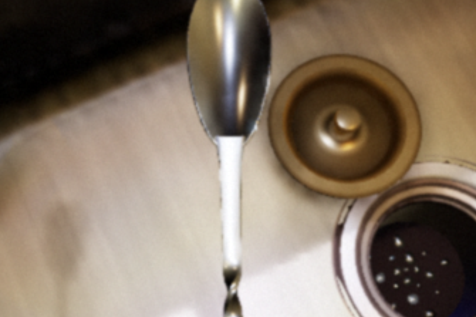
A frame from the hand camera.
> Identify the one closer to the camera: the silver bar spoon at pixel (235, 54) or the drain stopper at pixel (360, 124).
the silver bar spoon
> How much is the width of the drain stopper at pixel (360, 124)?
82 mm
